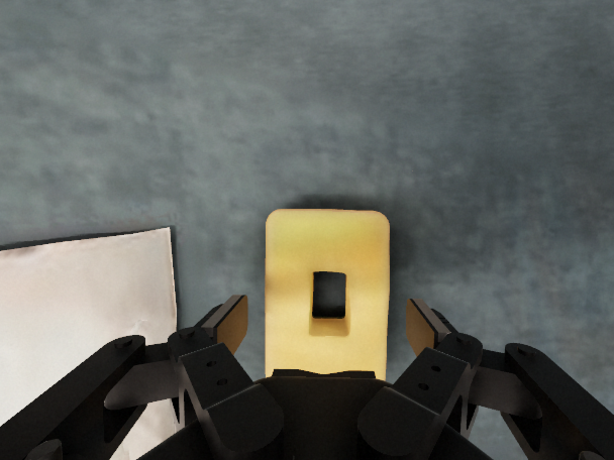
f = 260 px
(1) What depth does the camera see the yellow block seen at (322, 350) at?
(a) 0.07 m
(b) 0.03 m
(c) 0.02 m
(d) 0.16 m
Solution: (d)
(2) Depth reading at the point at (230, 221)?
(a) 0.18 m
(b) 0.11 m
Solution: (a)
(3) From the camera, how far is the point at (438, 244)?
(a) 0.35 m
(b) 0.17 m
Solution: (b)
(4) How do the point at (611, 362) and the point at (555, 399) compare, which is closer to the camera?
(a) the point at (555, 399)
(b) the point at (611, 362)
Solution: (a)
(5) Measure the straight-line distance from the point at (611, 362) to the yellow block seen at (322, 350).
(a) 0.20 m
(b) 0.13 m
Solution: (a)
